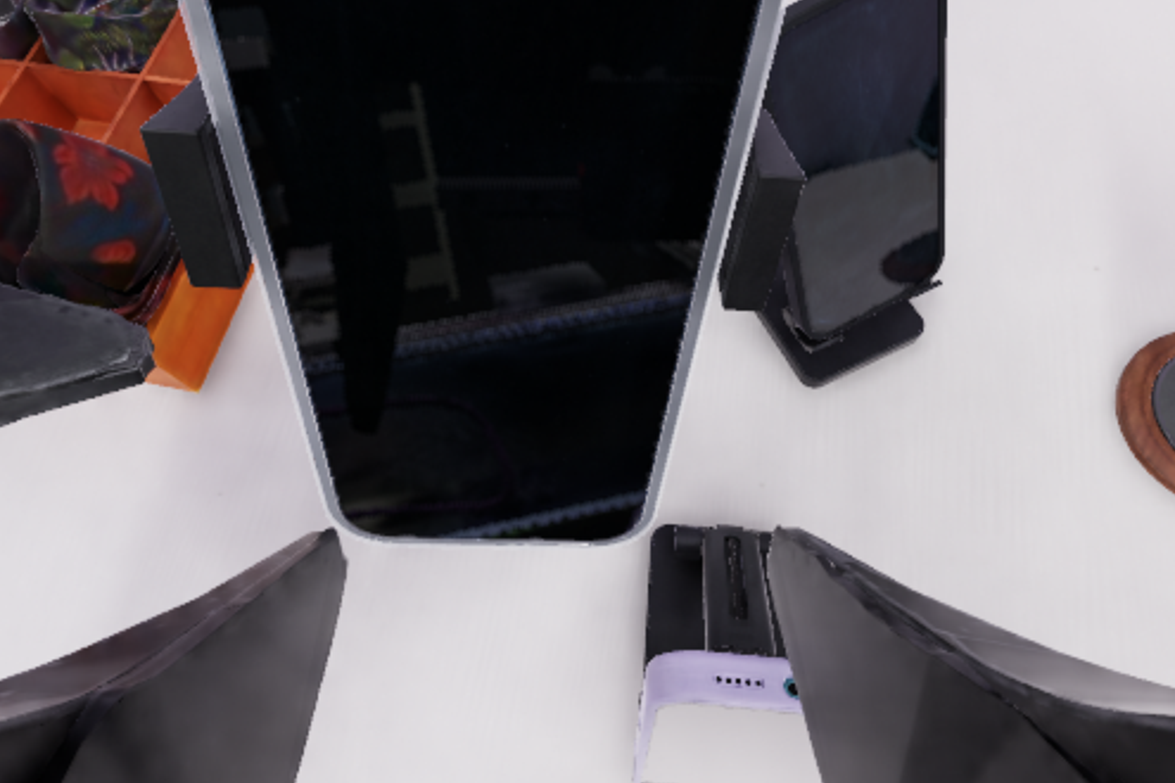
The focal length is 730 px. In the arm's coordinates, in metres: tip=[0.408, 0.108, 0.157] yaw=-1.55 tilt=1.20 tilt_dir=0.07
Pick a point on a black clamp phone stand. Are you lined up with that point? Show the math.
Black clamp phone stand: pixel (198, 145)
Where the gripper would land if lowered straight down: (613, 628)
Gap right in the picture: about -0.040 m
Gap up in the picture: about 0.038 m
Picture right, in the arm's axes = (cos(yaw), sin(yaw)) = (cos(-1.55), sin(-1.55)) = (0.021, -1.000)
Picture up, in the arm's axes = (-sin(yaw), cos(yaw)) = (1.000, 0.021)
Move = gap right * picture right + gap up * picture up = -0.040 * (0.021, -1.000) + 0.038 * (1.000, 0.021) = (0.037, 0.041) m
Target = tip + move = (0.408, 0.108) + (0.037, 0.041) = (0.445, 0.149) m
Distance to move = sqrt(0.037^2 + 0.041^2) = 0.055 m
Lined up (within 0.02 m)? 0.055 >= 0.02, so no
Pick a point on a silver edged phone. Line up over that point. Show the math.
Silver edged phone: pixel (402, 13)
Where the gripper would land if lowered straight down: (613, 628)
Gap right in the picture: about -0.010 m
Gap up in the picture: about 0.048 m
Picture right, in the arm's axes = (cos(yaw), sin(yaw)) = (cos(-1.55), sin(-1.55)) = (0.021, -1.000)
Picture up, in the arm's axes = (-sin(yaw), cos(yaw)) = (1.000, 0.021)
Move = gap right * picture right + gap up * picture up = -0.010 * (0.021, -1.000) + 0.048 * (1.000, 0.021) = (0.048, 0.011) m
Target = tip + move = (0.408, 0.108) + (0.048, 0.011) = (0.456, 0.119) m
Distance to move = sqrt(0.048^2 + 0.011^2) = 0.049 m
Lined up already (within 0.02 m)? 0.049 >= 0.02, so no
